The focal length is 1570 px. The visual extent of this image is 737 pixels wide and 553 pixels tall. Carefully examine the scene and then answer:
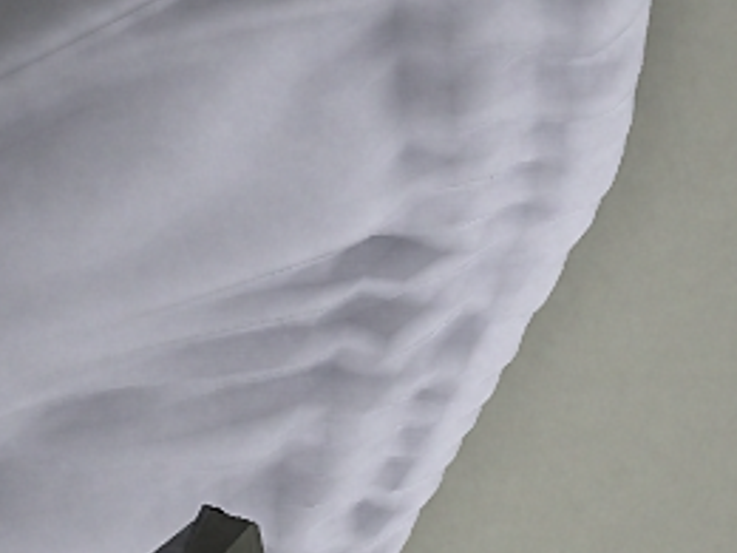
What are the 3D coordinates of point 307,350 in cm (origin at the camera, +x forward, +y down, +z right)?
(21.1, 1.0, -0.8)

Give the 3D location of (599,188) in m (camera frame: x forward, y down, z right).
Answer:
(0.195, -0.011, 0.029)

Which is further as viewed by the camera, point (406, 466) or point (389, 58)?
point (406, 466)

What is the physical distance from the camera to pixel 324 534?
236mm

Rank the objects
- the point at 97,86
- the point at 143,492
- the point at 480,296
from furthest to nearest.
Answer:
the point at 143,492
the point at 480,296
the point at 97,86

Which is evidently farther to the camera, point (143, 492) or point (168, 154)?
point (143, 492)

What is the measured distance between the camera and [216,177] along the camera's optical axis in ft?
0.620

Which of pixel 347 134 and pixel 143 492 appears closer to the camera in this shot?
pixel 347 134

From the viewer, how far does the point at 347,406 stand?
217 mm

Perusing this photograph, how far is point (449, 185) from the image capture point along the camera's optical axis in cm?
19.0

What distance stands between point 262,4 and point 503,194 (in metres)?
0.041

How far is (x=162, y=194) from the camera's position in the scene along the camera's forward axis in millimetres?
188

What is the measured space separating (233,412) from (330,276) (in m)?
0.028

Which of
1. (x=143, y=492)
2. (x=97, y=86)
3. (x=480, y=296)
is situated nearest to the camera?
(x=97, y=86)

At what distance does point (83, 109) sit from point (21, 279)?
2.5 cm

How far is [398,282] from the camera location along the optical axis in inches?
7.94

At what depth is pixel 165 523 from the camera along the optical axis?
0.232m

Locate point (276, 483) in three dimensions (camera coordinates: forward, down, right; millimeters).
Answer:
(233, 30, -14)

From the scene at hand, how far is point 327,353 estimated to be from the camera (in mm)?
211

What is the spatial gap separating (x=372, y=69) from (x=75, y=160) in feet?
0.120

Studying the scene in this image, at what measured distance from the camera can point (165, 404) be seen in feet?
0.717
